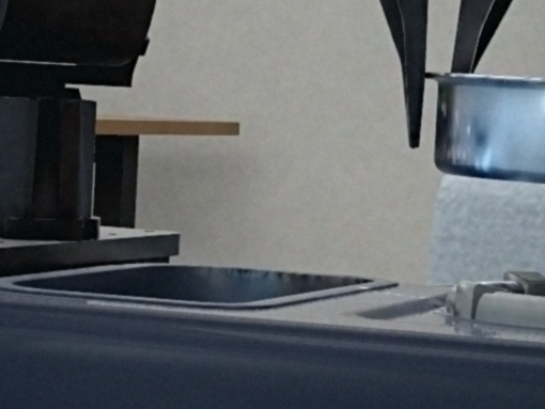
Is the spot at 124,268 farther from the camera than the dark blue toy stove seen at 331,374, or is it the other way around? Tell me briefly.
The spot at 124,268 is deeper.

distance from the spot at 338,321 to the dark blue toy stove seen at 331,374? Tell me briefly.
Best guess: 2.1 cm.

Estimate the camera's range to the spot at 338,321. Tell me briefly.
Around 65.5 cm.

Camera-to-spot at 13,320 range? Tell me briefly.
Around 67.1 cm.

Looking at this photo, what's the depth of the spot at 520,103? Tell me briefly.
Estimated at 72.0 cm.

